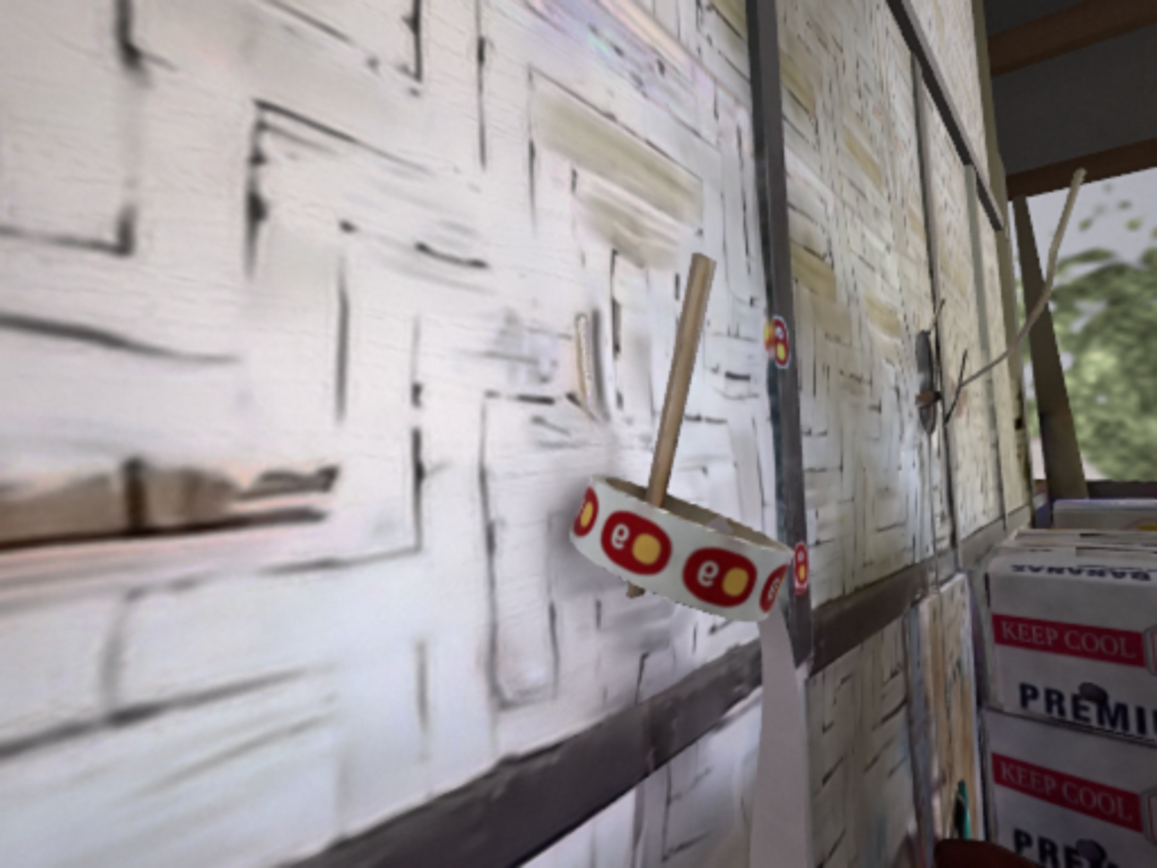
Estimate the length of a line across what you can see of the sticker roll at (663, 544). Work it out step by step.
Real size ≈ 9.4 cm
Edge pixels: (578, 510), (779, 590)
Apparent size = √((779 - 578)² + (590 - 510)²) = 216 px
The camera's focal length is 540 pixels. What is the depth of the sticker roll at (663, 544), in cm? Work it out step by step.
Depth = focal length · real size / apparent size = 540 · 9.4 / 216 = 23.5 cm
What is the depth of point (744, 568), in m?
0.218
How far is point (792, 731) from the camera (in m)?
0.277
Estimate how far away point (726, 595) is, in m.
0.217
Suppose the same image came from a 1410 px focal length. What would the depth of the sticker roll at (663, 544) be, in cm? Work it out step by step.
Depth = focal length · real size / apparent size = 1410 · 9.4 / 216 = 61.4 cm
